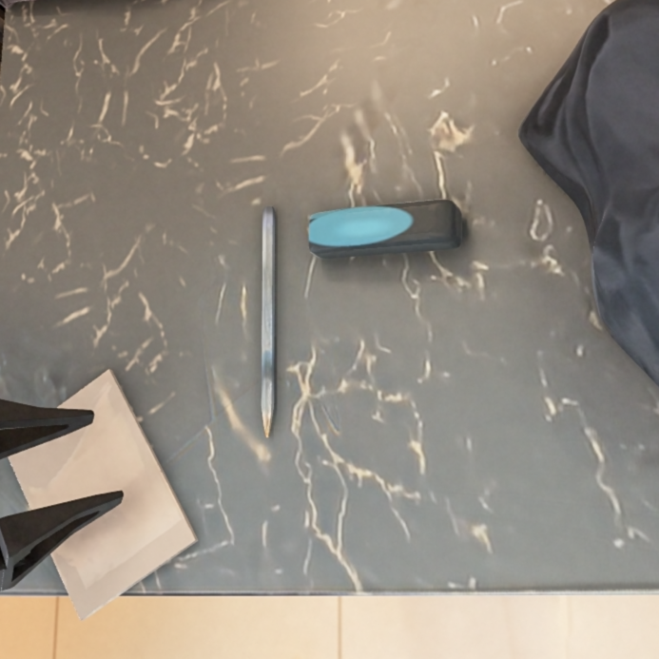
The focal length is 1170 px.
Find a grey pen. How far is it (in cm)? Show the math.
Position in the image: (269, 375)
Endpoints: (268, 206), (268, 437)
Apparent size = 437 - 206 = 231 px
True size ≈ 14.3 cm
Distance = focal length · true size / apparent size = 1170 · 14.3 / 231 = 72.4 cm
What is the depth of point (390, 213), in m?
0.679
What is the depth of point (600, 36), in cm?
60.8
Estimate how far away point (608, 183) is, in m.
0.630
